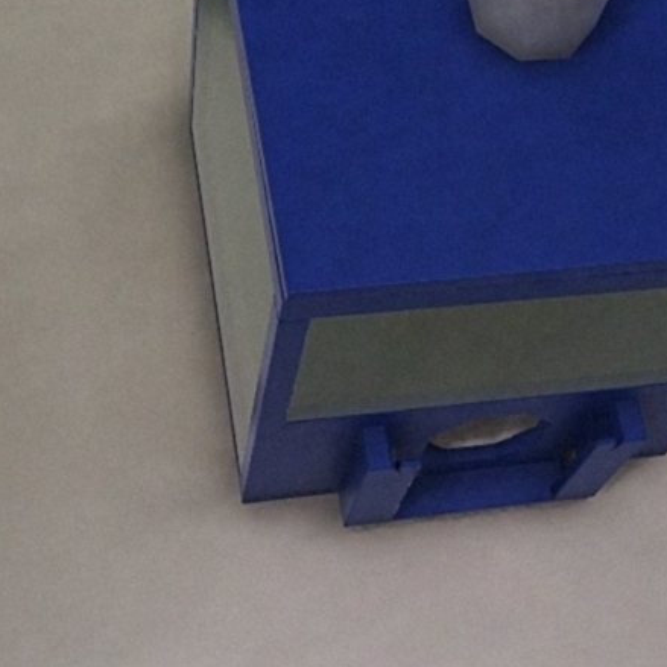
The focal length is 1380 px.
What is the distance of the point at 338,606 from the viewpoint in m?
0.25

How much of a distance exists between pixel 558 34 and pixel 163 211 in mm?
110

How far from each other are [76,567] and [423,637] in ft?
0.21

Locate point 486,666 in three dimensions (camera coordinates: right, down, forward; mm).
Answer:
(28, 60, 247)

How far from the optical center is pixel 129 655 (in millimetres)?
241

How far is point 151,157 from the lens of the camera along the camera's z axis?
0.930 feet

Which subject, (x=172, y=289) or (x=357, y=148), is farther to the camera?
(x=172, y=289)

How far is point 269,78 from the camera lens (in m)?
0.19

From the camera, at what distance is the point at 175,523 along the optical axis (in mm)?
252

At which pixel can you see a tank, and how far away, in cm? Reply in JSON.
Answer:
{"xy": [514, 430], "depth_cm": 25.2}

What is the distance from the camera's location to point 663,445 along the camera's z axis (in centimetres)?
26.3

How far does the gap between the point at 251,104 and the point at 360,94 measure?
0.59 inches

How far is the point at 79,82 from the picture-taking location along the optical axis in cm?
28.9

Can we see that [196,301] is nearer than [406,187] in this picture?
No

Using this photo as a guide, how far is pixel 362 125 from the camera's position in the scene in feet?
0.62

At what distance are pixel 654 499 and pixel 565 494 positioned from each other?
0.02 m

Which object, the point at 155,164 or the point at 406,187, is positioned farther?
the point at 155,164

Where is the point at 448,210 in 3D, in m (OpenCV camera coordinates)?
(0.015, -0.016, 0.184)
